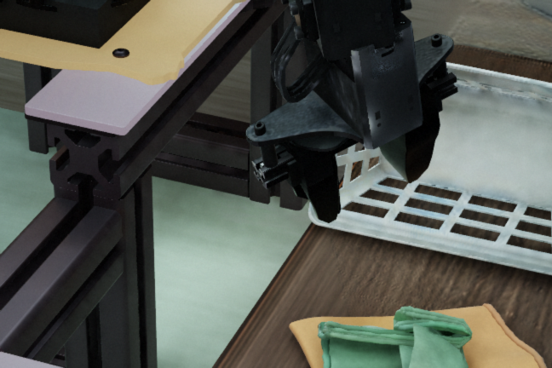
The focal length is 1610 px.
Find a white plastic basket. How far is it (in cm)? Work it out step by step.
Pixel: (508, 135)
Edges: (438, 251), (477, 68)
Apparent span = sqrt((477 - 438)**2 + (251 - 68)**2) = 187 px
Physical span ~ 10.1 cm
Depth = focal length * physical span / apparent span = 1610 * 10.1 / 187 = 87.0 cm
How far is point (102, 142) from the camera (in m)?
0.805
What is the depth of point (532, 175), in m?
0.901
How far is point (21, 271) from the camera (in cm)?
79.2
